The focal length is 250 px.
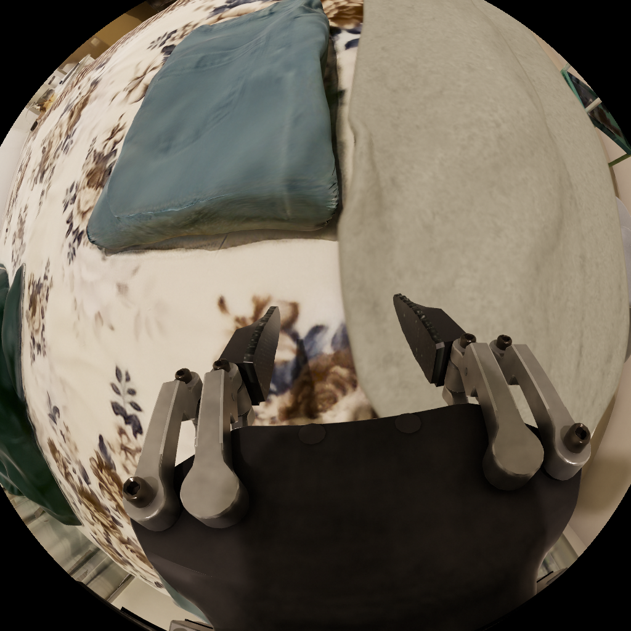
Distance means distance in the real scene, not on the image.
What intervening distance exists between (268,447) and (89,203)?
383mm

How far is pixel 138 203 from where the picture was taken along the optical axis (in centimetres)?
14.8

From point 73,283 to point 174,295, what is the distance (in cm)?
21.8

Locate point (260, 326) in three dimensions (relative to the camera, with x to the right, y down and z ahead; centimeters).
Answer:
(-2.2, 0.5, 9.7)

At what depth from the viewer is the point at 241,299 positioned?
0.18m

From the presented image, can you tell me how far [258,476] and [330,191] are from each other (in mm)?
141

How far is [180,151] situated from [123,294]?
0.15m

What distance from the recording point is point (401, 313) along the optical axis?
0.11 meters

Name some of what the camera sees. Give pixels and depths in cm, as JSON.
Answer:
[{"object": "folded blue jeans", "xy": [242, 138], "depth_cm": 11.9}]

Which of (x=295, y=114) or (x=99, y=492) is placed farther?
(x=99, y=492)

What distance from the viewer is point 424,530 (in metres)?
0.03

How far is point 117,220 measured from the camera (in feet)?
0.52

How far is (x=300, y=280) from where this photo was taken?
0.18 m

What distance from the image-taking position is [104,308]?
8.10 inches

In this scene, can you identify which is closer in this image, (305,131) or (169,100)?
(305,131)

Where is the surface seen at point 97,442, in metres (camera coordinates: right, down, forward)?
(-0.340, 0.197, 0.239)

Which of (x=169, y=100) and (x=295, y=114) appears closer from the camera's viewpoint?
(x=295, y=114)

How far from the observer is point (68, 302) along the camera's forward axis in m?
0.23
